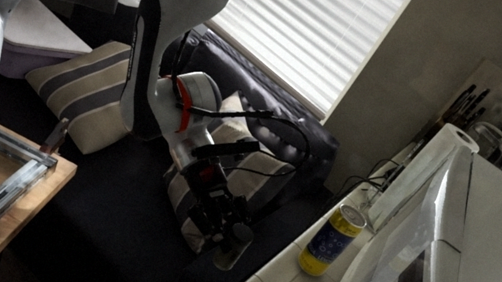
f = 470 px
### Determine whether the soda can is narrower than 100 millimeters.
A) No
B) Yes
B

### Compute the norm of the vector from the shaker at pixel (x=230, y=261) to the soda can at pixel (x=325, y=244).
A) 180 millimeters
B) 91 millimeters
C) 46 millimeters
A

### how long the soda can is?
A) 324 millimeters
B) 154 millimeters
B

